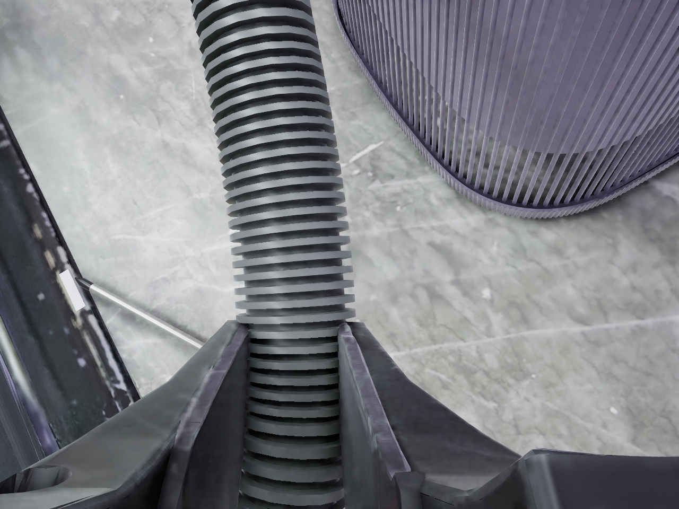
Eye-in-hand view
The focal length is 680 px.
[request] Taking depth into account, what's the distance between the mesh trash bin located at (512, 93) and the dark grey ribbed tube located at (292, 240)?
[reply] 16.7 centimeters
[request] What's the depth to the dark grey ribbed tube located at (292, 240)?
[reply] 13.3 centimeters
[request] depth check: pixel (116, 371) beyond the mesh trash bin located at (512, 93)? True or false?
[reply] true
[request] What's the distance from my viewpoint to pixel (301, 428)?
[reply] 13.2 centimeters
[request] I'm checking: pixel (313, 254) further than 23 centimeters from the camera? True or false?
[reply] false
